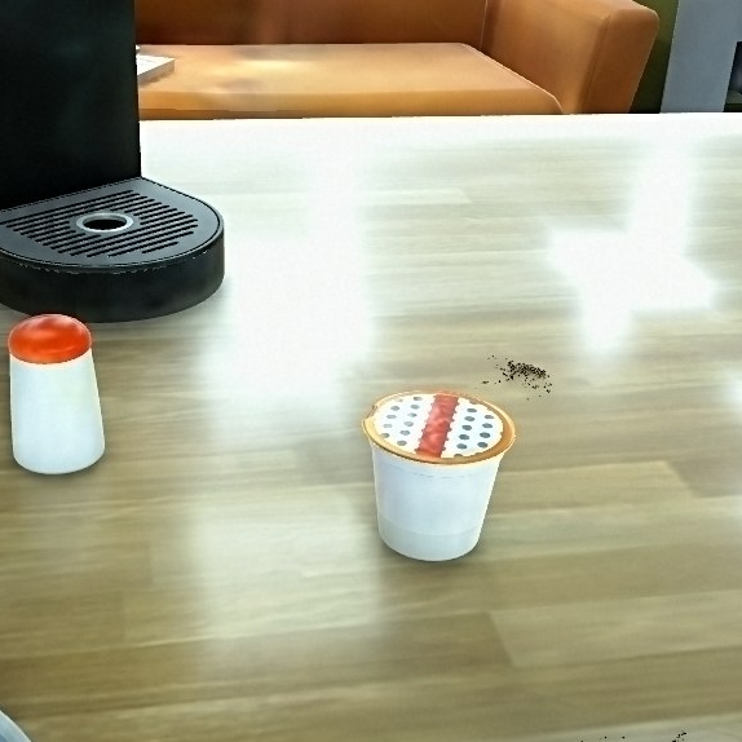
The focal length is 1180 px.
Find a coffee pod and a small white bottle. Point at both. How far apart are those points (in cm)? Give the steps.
Coffee pod: pixel (431, 513), depth ≈ 38.4 cm
Small white bottle: pixel (44, 406), depth ≈ 42.2 cm
Offset across the image ≈ 14.0 cm
Depth offset = 42.2 - 38.4 = 3.8 cm
Total distance = √(offset across the image² + depth offset²) = √(14.0² + 3.8²) = 14.5 cm
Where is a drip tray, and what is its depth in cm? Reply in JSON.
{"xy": [175, 234], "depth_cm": 57.8}
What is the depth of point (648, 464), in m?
0.458
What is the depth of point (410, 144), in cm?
83.5
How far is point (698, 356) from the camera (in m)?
0.546
